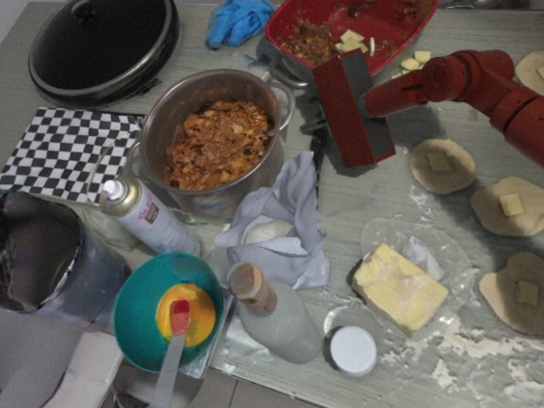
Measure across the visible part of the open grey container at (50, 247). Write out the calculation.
Actual span: about 16.2 cm
Edges: (24, 314), (67, 205)
Span in pixels = sqrt((67 - 24)^2 + (314 - 205)^2) = 117 px
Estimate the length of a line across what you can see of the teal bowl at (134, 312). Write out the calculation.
Actual span: about 16.7 cm
Edges: (124, 356), (212, 269)
Span in pixels = sqrt((212 - 124)^2 + (356 - 269)^2) = 124 px
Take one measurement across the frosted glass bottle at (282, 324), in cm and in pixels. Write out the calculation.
Actual span: about 6.0 cm
Edges: (261, 344), (305, 305)
Span in pixels = sqrt((305 - 261)^2 + (344 - 305)^2) = 59 px
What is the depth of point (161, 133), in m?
0.769
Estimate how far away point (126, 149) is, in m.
0.874
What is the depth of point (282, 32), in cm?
83.3
